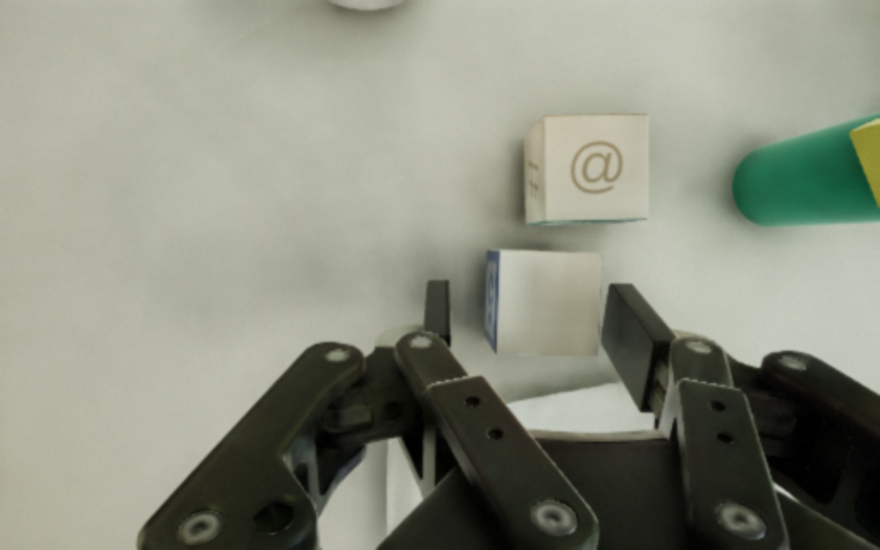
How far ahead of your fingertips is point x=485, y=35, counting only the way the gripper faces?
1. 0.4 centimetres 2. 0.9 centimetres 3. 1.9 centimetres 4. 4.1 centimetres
4
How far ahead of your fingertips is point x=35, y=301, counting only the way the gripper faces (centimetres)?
0.9 centimetres
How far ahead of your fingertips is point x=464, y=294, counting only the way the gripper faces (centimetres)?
1.2 centimetres
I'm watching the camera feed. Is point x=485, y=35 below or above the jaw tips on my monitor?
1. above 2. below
1
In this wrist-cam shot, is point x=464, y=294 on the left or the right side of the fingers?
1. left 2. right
1
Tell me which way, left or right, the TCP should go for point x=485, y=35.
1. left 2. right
1
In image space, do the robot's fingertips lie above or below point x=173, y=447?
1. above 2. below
1
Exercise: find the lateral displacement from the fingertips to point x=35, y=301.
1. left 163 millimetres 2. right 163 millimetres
1
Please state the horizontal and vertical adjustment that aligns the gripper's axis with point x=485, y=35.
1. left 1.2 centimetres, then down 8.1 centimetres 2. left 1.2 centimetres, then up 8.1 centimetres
2
